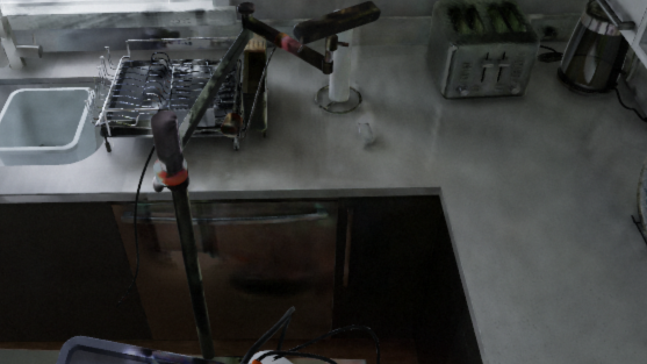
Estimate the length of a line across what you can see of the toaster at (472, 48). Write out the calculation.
Physical span ≈ 34.3 cm
Edge pixels: (427, 50), (539, 46)
Span in pixels = √((539 − 427)² + (50 − 46)²) = 112 px
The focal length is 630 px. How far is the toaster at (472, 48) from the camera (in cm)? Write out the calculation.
Distance from the camera = focal length × physical span / span in pixels = 630 × 34.3 / 112 = 192.9 cm
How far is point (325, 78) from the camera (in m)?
2.000
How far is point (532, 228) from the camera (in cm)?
152.6
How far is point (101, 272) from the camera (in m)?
1.939
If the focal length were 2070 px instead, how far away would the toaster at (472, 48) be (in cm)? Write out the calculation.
Distance from the camera = focal length × physical span / span in pixels = 2070 × 34.3 / 112 = 633.9 cm
